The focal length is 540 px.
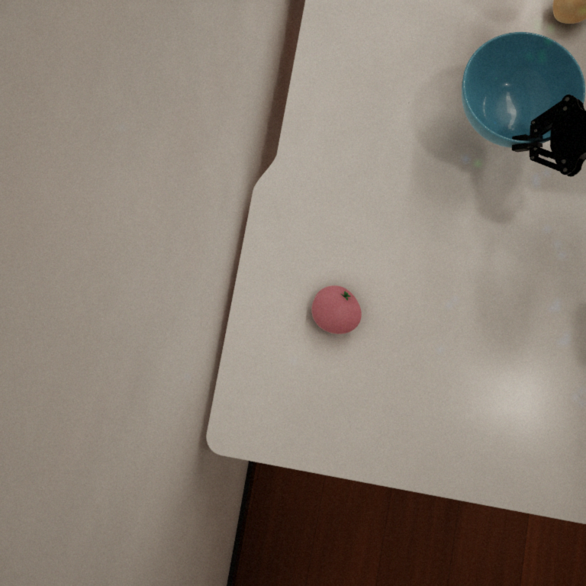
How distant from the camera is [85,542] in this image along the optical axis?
0.43 metres

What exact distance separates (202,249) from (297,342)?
8.12 inches

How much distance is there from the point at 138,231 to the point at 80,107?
0.13 metres

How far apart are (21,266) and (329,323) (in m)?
0.48

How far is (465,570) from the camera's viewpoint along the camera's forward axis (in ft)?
4.50

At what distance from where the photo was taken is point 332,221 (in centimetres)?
78.4

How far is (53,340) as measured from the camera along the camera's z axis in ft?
1.08

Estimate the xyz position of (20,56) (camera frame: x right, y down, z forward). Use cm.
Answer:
(-13.0, -11.2, 25.8)

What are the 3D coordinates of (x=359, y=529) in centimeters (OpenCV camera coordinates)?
(17.1, 61.2, 140.6)

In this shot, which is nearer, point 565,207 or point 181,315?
point 181,315

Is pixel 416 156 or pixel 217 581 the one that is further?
pixel 217 581

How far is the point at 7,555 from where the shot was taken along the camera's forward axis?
1.038ft

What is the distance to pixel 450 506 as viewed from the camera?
1401mm

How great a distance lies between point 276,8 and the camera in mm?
835

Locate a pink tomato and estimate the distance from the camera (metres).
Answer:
(337,307), 0.717 metres

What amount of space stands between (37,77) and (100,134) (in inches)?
2.91

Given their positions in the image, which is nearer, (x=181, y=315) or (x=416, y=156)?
(x=181, y=315)

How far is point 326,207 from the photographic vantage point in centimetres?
78.8
